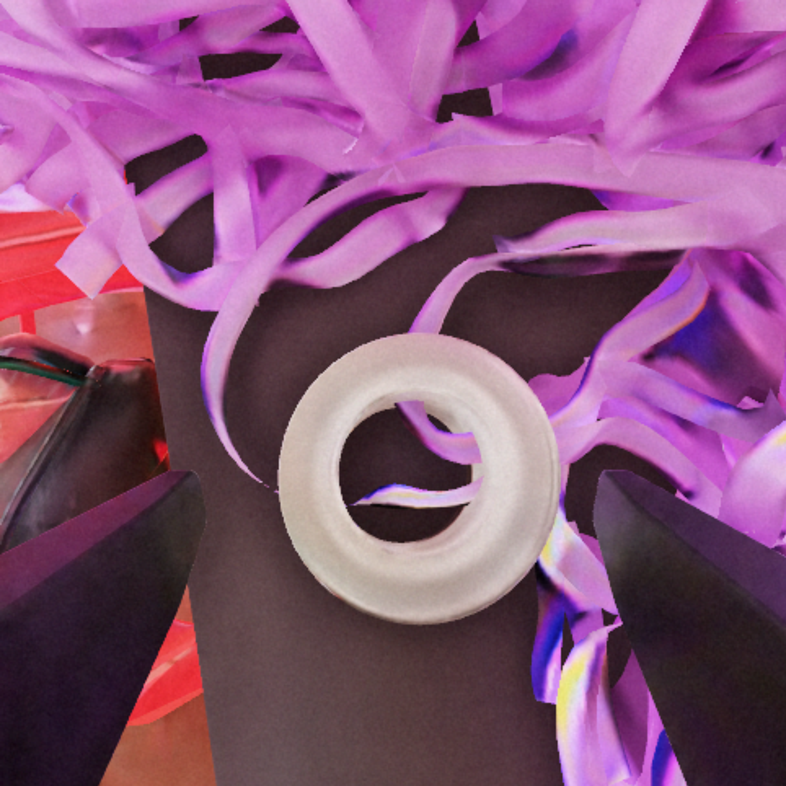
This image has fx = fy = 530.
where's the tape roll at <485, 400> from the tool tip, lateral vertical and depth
Right: 15 mm, up: 13 mm, forward: 10 mm
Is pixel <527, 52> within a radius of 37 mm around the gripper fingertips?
Nope
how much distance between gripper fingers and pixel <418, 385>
Approx. 20 mm
